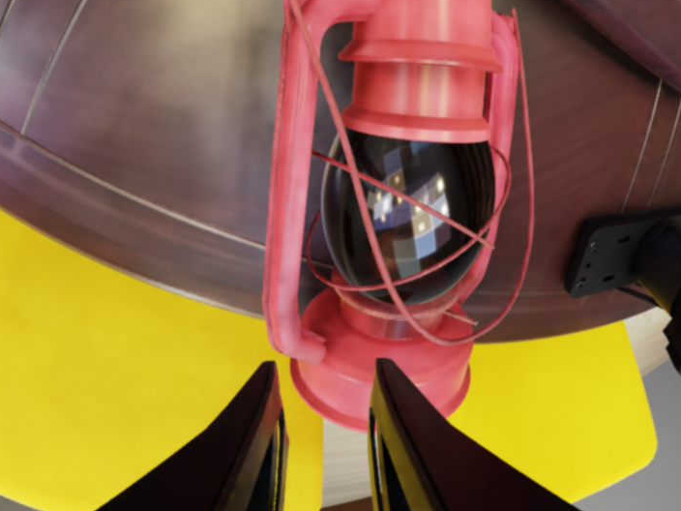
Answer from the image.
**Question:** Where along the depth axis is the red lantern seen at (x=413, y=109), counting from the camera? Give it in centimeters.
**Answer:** Approximately 14.1 centimetres

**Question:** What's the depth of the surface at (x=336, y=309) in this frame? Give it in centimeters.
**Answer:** Approximately 21.8 centimetres

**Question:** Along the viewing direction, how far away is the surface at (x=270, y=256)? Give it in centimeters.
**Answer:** Approximately 16.0 centimetres

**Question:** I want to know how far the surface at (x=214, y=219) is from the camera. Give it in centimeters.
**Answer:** Approximately 23.2 centimetres

